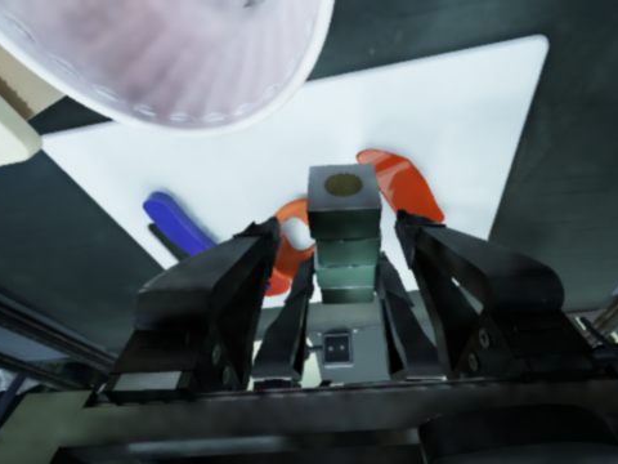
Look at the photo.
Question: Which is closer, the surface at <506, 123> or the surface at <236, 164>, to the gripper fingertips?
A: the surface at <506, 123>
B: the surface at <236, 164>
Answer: B: the surface at <236, 164>

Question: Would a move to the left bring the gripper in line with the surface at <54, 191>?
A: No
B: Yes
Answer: B: Yes

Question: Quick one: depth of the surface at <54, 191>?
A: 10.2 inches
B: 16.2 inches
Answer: A: 10.2 inches

